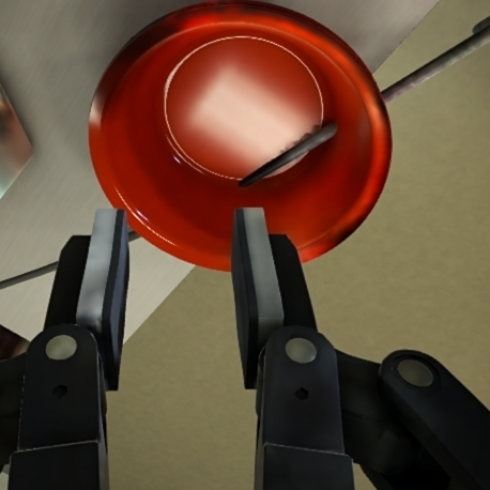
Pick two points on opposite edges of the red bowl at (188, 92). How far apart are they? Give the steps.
True span ≈ 15.5 cm
Edge pixels: (90, 153), (389, 118)
Span in pixels = √((389 − 90)² + (153 − 118)²) = 301 px
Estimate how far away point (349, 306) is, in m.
1.632
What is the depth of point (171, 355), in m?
1.855
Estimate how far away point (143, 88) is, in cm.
34.2
